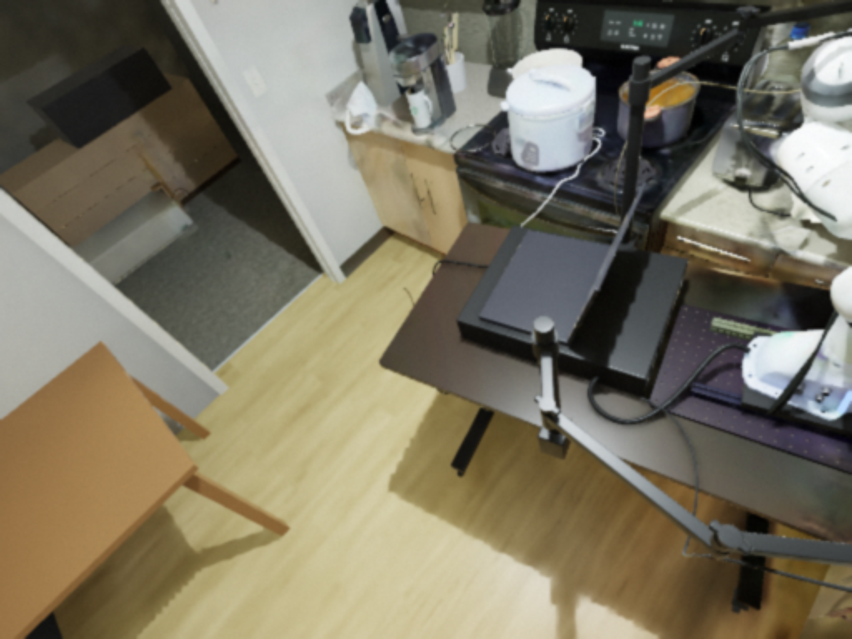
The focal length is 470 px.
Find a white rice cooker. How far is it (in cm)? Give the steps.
Location: (553, 135)
Edges: (507, 118), (594, 118)
Size in the image = 594 - 507 = 87 px
Real size: about 25.7 cm
Distance = focal length * real size / size in the image = 470 * 25.7 / 87 = 138.8 cm
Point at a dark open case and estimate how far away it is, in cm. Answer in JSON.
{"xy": [559, 277], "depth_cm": 121.7}
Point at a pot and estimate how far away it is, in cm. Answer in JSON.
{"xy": [669, 122], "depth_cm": 141.9}
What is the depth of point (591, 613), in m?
1.563
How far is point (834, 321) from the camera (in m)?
0.820
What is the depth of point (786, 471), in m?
0.924
